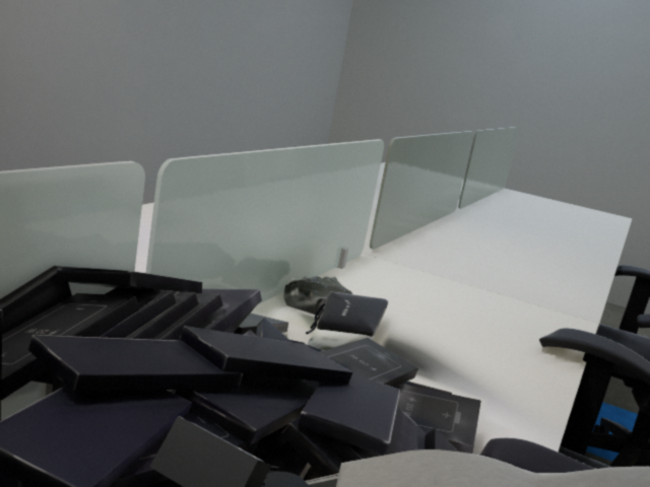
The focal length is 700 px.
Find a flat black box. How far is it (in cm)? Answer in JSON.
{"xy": [164, 360], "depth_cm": 69.7}
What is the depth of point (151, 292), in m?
0.842
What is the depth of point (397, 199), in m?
1.943
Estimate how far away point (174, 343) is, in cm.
76.5
